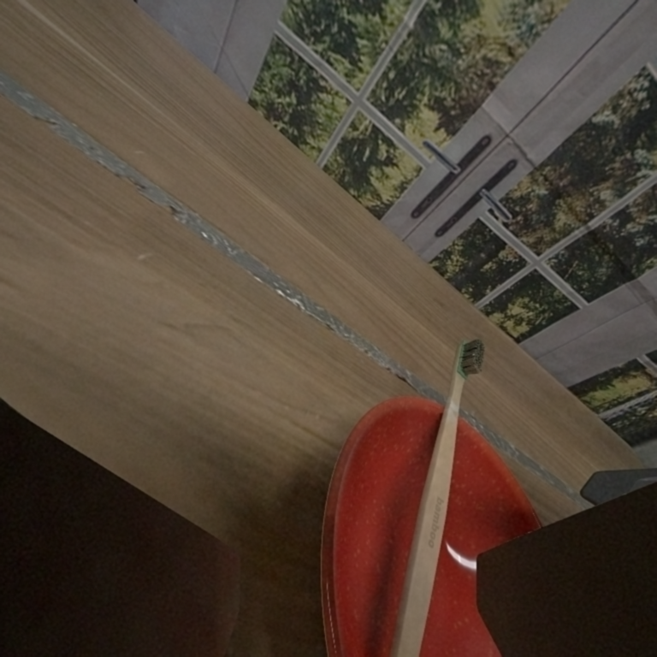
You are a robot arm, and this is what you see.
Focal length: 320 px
Could you work out how far sideways the hand needs to shift to line up with point column 208, row 232, in m?
Answer: Left 0.094 m
Tell me how much farther the gripper must advance to line up with the wooden brush. Measure in m.
Answer: 0.094 m
In a straight line, how far is point column 115, row 148 from the fingertips, in m?
Answer: 0.283 m
What's the approach distance from the fingertips to point column 208, row 232, in m?
Answer: 0.166 m
Before grasping the wooden brush, does the gripper need to go left? Write 1 for yes and 0 for no.
Answer: 0
Give the horizontal offset in the image from the fingertips to point column 265, row 463. Measure in m.
Answer: Left 0.039 m
Point column 265, row 463 — how far ahead of the fingertips along the approach axis, in m?
Answer: 0.098 m
